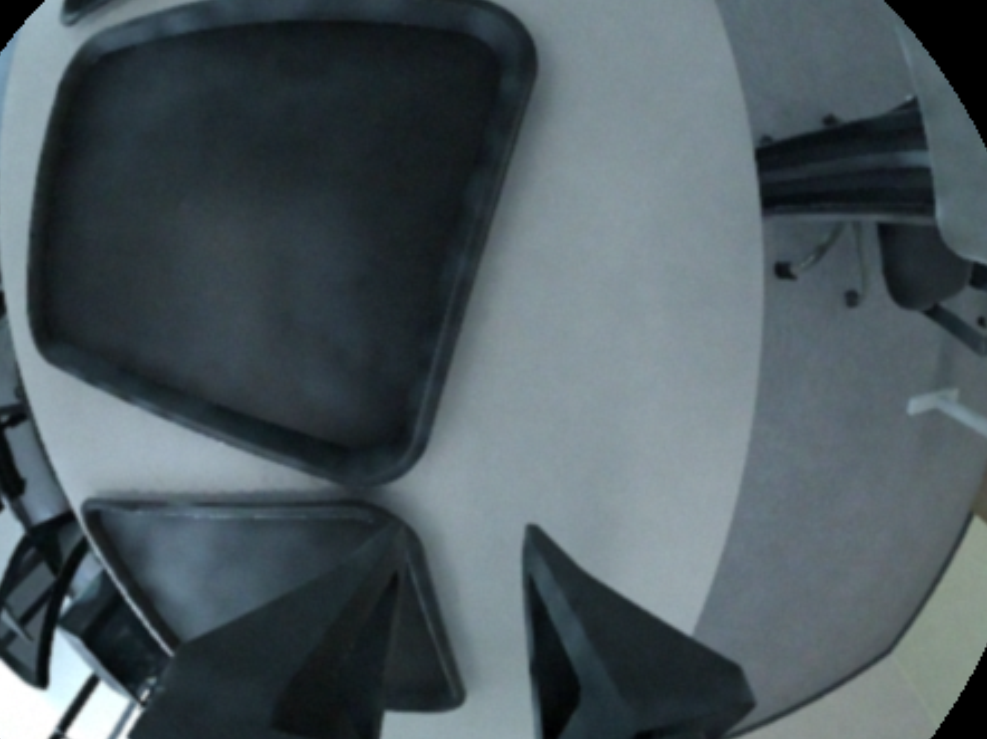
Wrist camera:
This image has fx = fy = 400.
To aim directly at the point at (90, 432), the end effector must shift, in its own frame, down.
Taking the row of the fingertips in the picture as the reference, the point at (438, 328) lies above it.
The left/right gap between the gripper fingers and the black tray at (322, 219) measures 9 centimetres left.
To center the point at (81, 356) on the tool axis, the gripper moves 34 centimetres left and 3 centimetres up.
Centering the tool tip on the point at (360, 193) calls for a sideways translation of 6 centimetres left.
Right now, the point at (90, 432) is 40 centimetres from the gripper tips.
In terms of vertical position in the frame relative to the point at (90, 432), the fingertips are further down.
